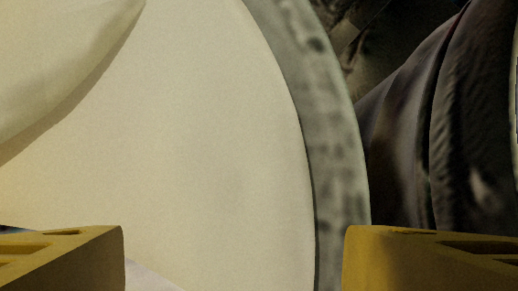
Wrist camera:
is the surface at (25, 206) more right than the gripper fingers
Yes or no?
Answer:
no
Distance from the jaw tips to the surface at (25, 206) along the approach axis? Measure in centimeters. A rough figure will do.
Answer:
8
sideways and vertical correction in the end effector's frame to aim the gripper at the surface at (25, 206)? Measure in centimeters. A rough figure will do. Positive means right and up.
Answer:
[-7, -3]
